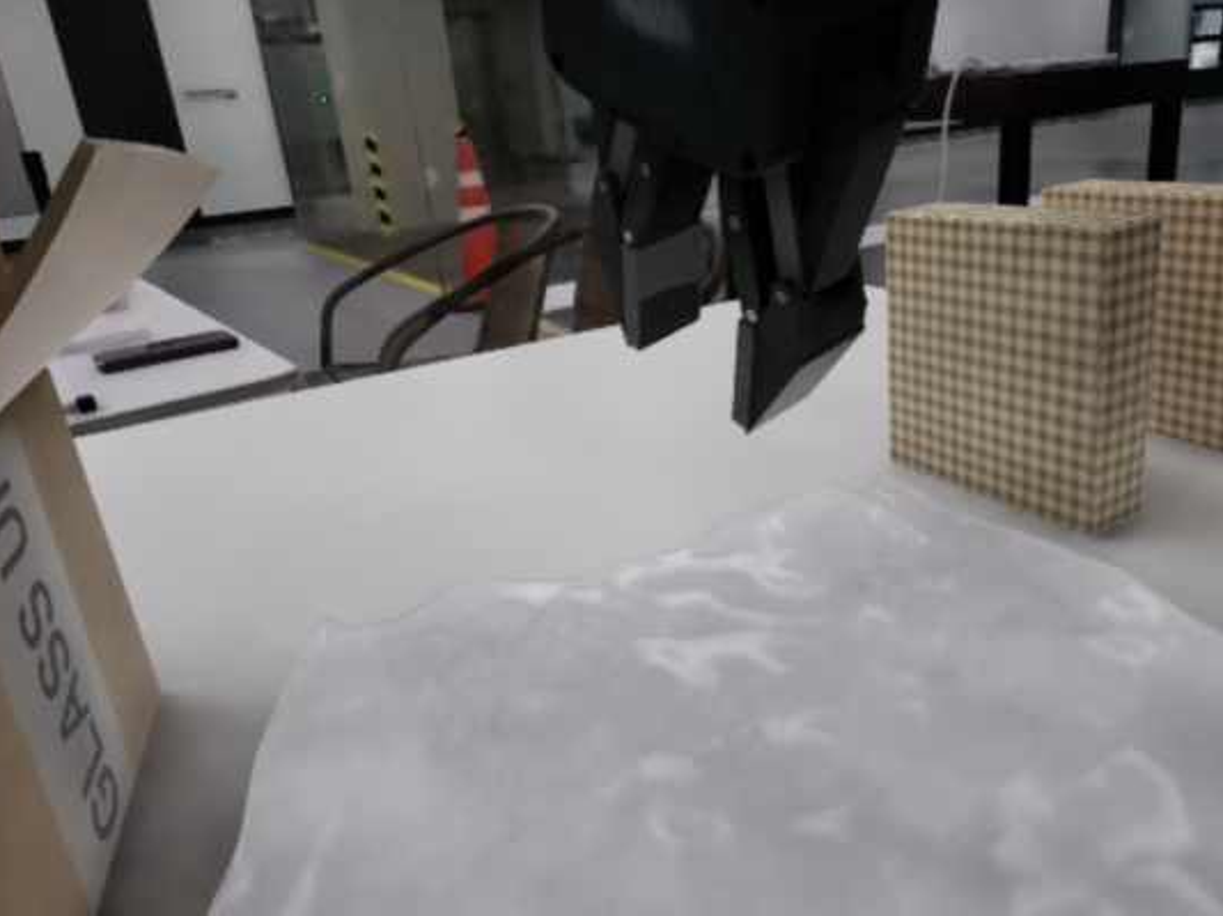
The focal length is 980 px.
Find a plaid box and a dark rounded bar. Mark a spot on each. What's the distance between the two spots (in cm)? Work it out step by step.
Plaid box: pixel (1040, 320), depth ≈ 32.2 cm
Dark rounded bar: pixel (170, 352), depth ≈ 116.8 cm
Difference in the image plane ≈ 76.0 cm
Depth difference = 116.8 − 32.2 = 84.6 cm
Straight-line distance = √(difference in the image plane² + depth difference²) = √(76.0² + 84.6²) = 113.7 cm
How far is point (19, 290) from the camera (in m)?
0.132
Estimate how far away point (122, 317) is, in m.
1.474
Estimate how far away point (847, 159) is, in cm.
21.3
